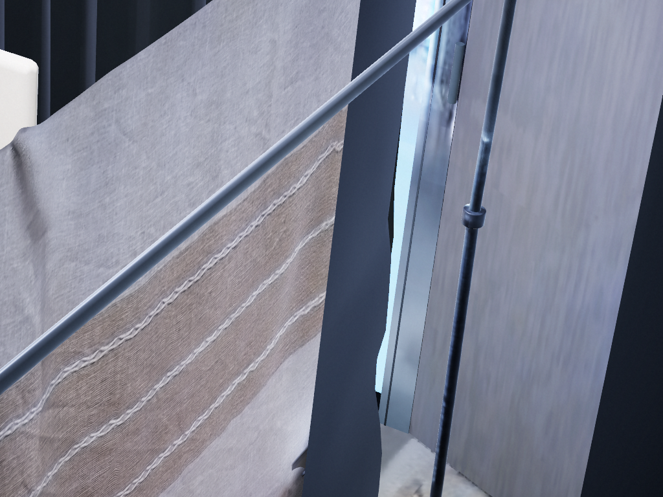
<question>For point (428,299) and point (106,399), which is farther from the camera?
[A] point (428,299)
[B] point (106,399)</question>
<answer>[A]</answer>
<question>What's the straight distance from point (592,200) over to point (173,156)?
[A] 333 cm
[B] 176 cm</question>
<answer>[B]</answer>
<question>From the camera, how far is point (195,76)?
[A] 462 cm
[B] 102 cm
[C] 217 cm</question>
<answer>[C]</answer>
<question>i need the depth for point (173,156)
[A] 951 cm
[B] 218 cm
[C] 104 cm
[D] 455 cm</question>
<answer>[B]</answer>
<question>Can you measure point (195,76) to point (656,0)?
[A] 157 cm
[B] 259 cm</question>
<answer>[A]</answer>
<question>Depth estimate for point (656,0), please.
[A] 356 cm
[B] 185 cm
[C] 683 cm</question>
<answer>[A]</answer>
